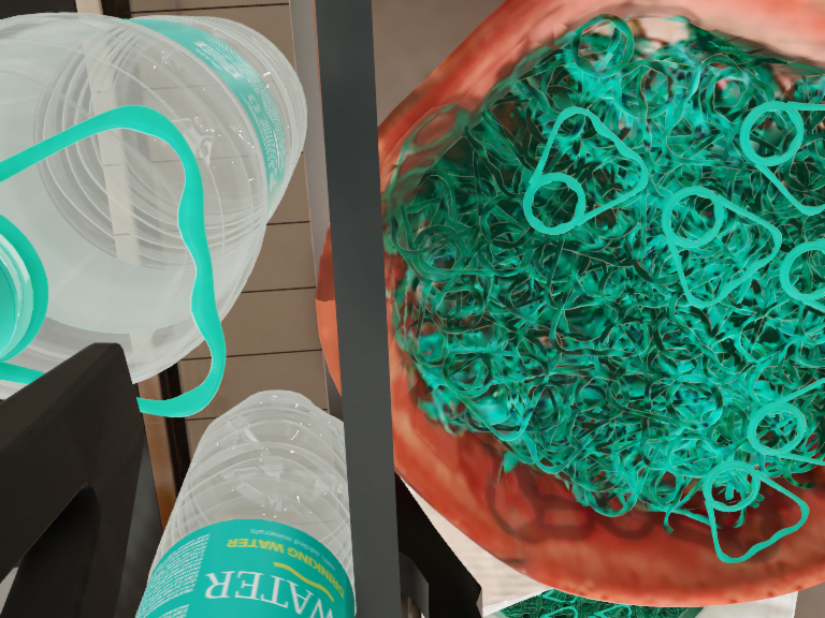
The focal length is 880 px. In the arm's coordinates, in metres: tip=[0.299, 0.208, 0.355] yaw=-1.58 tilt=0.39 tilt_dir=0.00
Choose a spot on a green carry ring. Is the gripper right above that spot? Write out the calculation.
Green carry ring: at (621, 147)
Going straight down, the gripper lands at: (428, 122)
Gap right in the picture ≈ 0.099 m
Gap up in the picture ≈ -0.012 m
Picture right, in the arm's axes = (cos(yaw), sin(yaw)) = (cos(-1.58), sin(-1.58)) = (-0.009, -1.000)
Picture up, in the arm's axes = (-sin(yaw), cos(yaw)) = (1.000, -0.009)
Move = gap right * picture right + gap up * picture up = 0.099 * (-0.009, -1.000) + (-0.012) * (1.000, -0.009) = (-0.013, -0.099) m
New position = tip + move = (0.299, 0.208) + (-0.013, -0.099) = (0.286, 0.109) m
Length of the move = sqrt((-0.013)^2 + (-0.099)^2) = 0.100 m
Lined up (within 0.02 m)? 0.100 >= 0.02, so no
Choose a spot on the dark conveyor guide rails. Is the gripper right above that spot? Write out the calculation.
Dark conveyor guide rails: at (349, 270)
Going straight down, the gripper lands at: (428, 122)
Gap right in the picture ≈ -0.032 m
Gap up in the picture ≈ -0.043 m
Picture right, in the arm's axes = (cos(yaw), sin(yaw)) = (cos(-1.58), sin(-1.58)) = (-0.009, -1.000)
Picture up, in the arm's axes = (-sin(yaw), cos(yaw)) = (1.000, -0.009)
Move = gap right * picture right + gap up * picture up = -0.032 * (-0.009, -1.000) + (-0.043) * (1.000, -0.009) = (-0.043, 0.032) m
New position = tip + move = (0.299, 0.208) + (-0.043, 0.032) = (0.256, 0.240) m
Length of the move = sqrt((-0.043)^2 + 0.032^2) = 0.054 m
Lined up (within 0.02 m)? 0.054 >= 0.02, so no
